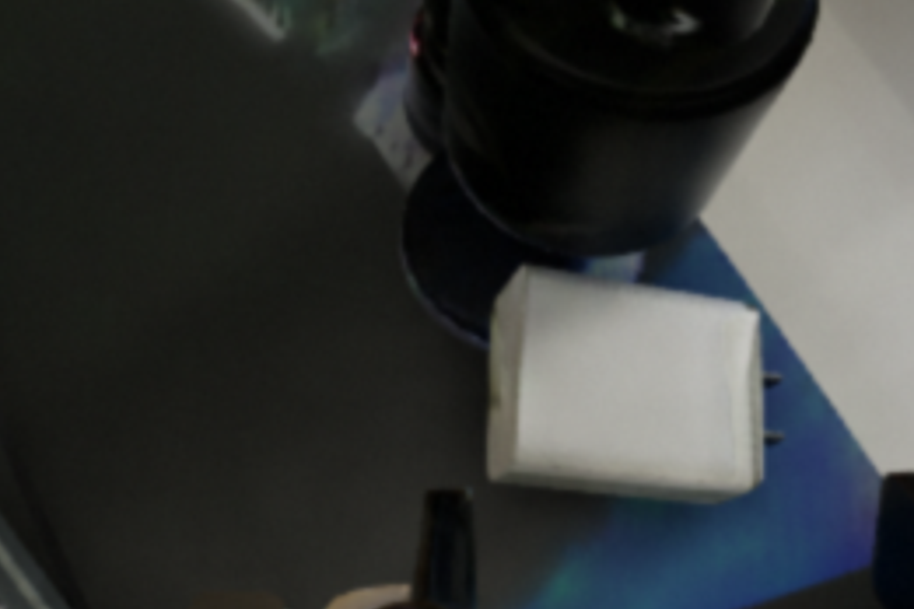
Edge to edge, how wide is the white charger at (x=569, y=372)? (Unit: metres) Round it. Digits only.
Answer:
0.05
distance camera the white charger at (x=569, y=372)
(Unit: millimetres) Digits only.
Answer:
192
